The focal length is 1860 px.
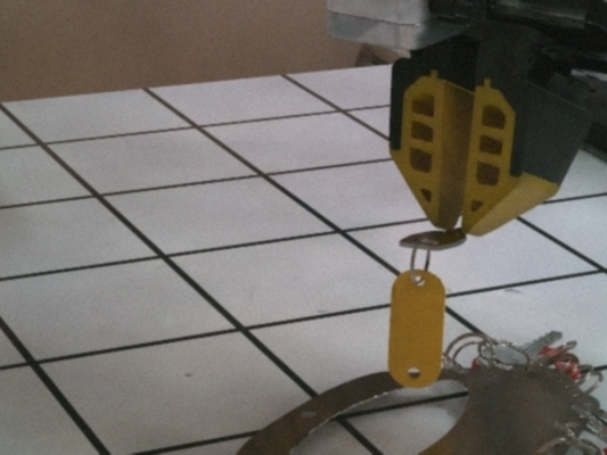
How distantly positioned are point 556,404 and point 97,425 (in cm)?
18.7

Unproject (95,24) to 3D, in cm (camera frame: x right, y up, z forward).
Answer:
(-14.5, 14.1, 129.5)

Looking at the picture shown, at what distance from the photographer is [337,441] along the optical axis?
753 millimetres

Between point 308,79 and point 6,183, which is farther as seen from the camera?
point 308,79

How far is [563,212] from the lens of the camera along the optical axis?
102.1 cm

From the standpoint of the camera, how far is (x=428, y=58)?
74.3cm

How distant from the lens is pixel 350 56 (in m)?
1.387

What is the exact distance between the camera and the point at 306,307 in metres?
0.884

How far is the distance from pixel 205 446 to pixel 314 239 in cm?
24.4

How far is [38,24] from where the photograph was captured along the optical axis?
127.8cm

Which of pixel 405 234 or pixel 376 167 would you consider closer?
pixel 405 234

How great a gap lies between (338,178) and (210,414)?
31.7 centimetres

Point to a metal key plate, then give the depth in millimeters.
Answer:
[498, 396], 765 millimeters

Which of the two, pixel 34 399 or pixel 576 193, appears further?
pixel 576 193

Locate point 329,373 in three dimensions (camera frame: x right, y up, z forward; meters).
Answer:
(0.011, -0.064, 0.814)

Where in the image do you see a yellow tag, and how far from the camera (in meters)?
(413, 350), 0.750 meters

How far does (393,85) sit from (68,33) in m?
0.577

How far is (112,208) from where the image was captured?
1.007 meters

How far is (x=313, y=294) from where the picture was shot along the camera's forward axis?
90.0 cm
